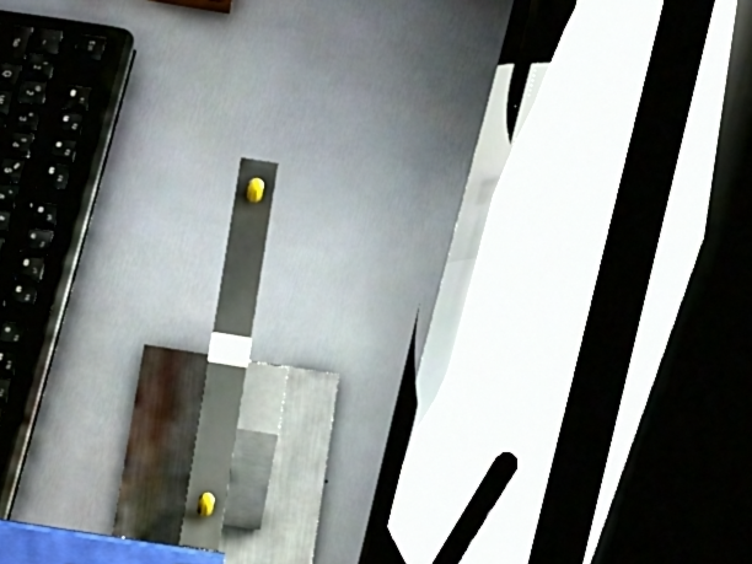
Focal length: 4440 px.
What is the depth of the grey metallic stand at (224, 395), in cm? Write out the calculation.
Real size ~ 11.9 cm
Endpoints: (137, 383), (332, 412)
Size in pixels = sqrt((332 - 137)**2 + (412 - 383)**2) = 197 px
Distance from the camera = focal length * real size / size in pixels = 4440 * 11.9 / 197 = 268.2 cm
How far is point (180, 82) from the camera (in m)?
2.80
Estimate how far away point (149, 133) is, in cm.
278.3
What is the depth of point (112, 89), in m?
2.75
